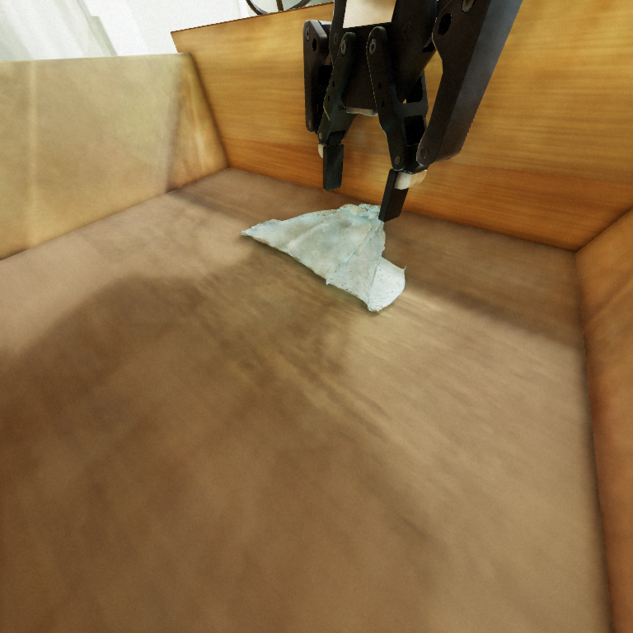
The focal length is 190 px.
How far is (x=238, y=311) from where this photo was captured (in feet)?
0.47

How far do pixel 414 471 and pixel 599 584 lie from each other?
0.204 ft

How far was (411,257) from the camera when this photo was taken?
0.564ft

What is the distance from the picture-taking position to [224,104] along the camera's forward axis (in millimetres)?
261

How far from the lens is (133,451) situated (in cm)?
9.4

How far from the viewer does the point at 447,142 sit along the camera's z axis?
107 millimetres

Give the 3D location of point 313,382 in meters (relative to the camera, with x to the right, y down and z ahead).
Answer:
(-0.002, 0.038, 0.111)

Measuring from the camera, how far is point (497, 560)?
7.0 cm

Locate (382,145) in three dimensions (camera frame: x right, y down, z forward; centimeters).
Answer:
(6.8, -17.5, 19.2)

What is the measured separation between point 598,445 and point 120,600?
207 millimetres

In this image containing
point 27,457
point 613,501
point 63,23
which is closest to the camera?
point 613,501

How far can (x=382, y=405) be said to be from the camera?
0.10 m

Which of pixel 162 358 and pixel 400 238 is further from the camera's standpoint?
pixel 400 238

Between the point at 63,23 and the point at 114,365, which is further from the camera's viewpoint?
the point at 63,23

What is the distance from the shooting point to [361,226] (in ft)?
0.61

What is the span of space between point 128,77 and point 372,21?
281 millimetres

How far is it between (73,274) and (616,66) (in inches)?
16.57

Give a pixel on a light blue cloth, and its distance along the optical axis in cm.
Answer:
(325, 235), 18.4 cm
